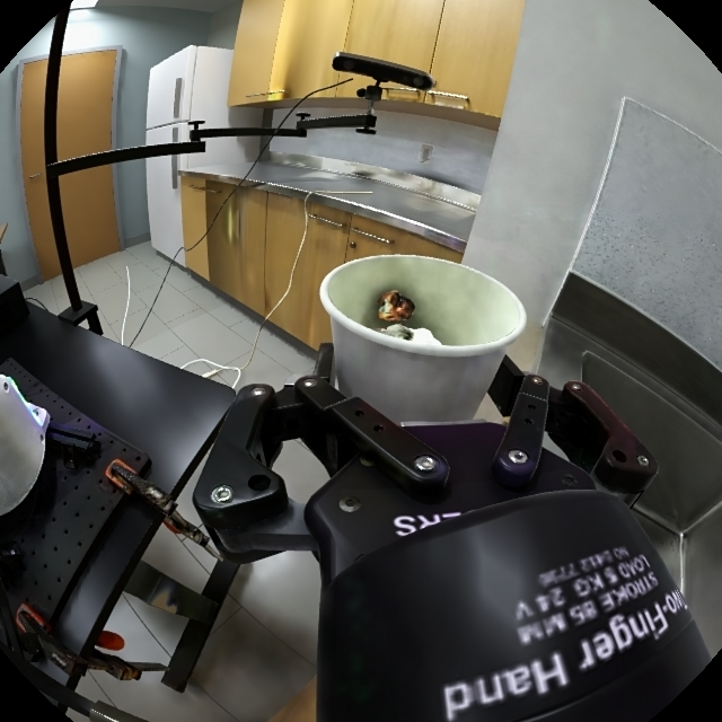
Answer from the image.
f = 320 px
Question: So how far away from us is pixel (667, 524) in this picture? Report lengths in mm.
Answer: 429

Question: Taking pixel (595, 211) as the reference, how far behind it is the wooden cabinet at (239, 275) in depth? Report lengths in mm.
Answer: 1282

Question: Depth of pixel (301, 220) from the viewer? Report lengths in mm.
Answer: 1238

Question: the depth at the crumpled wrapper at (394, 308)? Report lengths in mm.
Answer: 161

